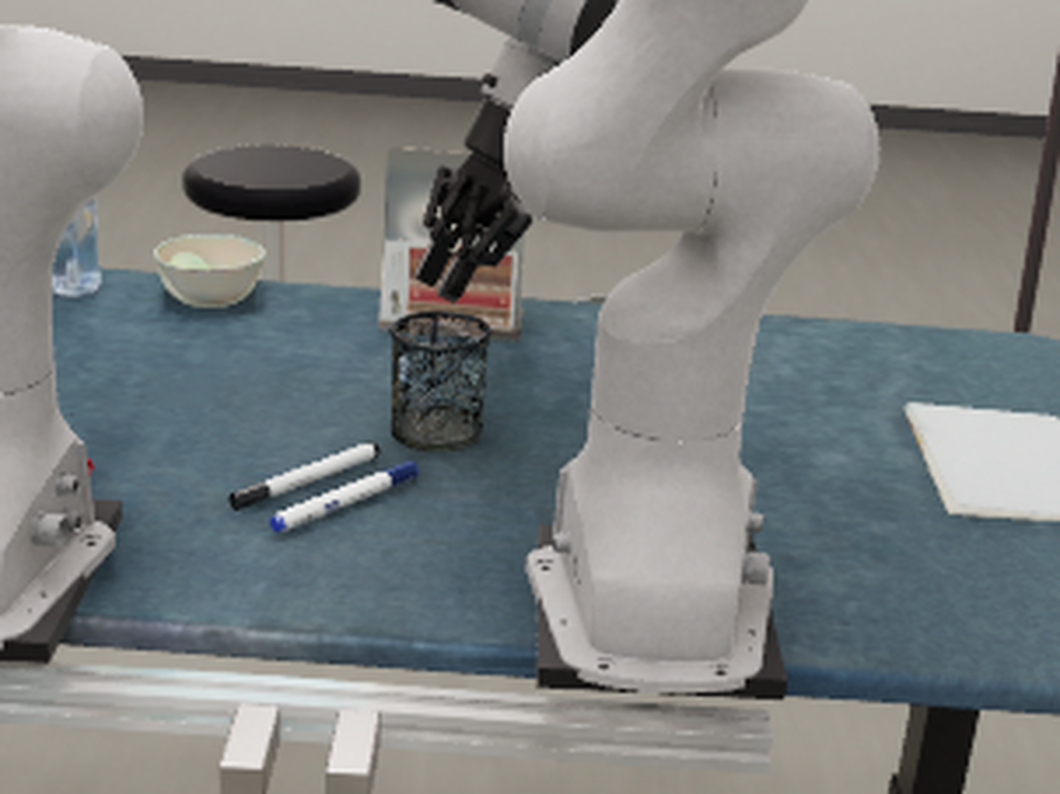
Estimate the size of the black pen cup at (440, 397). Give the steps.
Actual size ≈ 12.8 cm
Edge pixels: (440, 312), (440, 451)
Size in the image = 451 - 312 = 139 px
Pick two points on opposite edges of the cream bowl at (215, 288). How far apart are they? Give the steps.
Actual size ≈ 10.6 cm
Edge pixels: (158, 271), (262, 271)
Size in the image = 262 - 158 = 104 px
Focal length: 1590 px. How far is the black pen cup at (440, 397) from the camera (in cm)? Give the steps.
Depth = focal length * actual size / size in the image = 1590 * 12.8 / 139 = 146.4 cm
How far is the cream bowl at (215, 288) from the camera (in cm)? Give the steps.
Depth = focal length * actual size / size in the image = 1590 * 10.6 / 104 = 162.1 cm
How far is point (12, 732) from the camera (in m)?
2.19
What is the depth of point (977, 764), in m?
2.27
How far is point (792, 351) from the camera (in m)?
1.68
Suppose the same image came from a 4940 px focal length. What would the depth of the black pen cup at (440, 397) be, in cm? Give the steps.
Depth = focal length * actual size / size in the image = 4940 * 12.8 / 139 = 454.9 cm
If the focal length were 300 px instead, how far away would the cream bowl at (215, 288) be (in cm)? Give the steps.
Depth = focal length * actual size / size in the image = 300 * 10.6 / 104 = 30.6 cm
